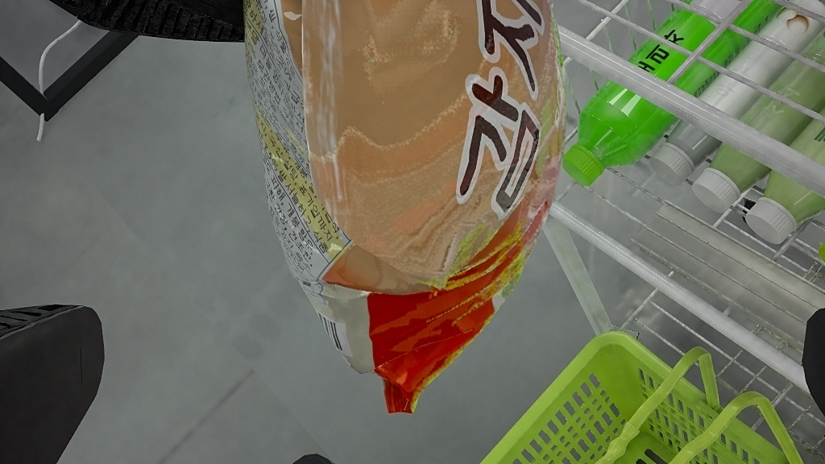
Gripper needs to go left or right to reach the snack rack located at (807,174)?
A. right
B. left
A
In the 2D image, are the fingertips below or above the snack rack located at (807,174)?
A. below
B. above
A
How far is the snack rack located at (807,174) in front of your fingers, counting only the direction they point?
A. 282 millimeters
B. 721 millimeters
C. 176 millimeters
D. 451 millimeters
A
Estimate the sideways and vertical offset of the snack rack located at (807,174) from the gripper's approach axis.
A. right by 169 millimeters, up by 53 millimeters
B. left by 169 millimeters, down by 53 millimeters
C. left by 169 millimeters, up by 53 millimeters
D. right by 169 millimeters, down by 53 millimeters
D
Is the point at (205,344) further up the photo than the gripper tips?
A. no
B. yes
A
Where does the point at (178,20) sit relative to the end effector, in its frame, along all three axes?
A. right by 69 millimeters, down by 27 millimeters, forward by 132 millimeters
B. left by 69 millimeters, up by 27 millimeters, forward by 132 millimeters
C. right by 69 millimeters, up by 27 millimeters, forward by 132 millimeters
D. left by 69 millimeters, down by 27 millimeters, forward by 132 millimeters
B
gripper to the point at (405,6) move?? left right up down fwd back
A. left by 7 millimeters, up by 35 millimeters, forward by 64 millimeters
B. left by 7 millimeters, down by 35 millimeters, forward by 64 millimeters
A
